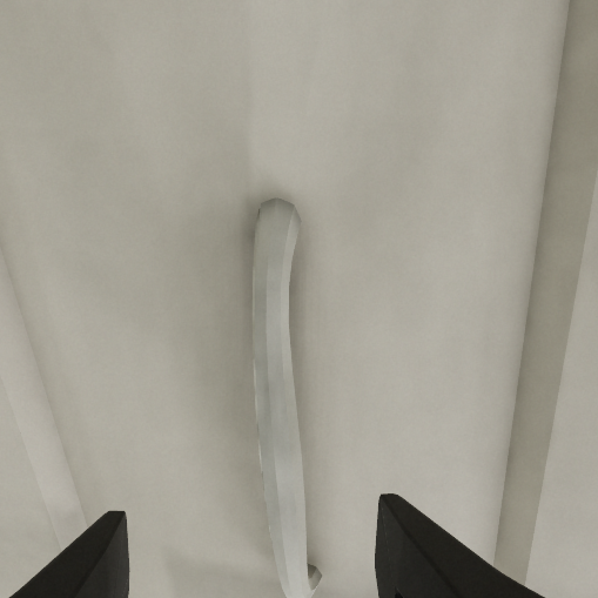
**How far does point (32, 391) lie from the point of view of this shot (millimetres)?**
It's roughly 165 millimetres from the lens.

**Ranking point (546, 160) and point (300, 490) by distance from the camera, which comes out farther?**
Point (300, 490) is deeper.

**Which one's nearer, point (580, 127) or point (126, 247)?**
Point (580, 127), by the look of it.

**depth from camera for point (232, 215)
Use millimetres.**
Approximately 125 millimetres.

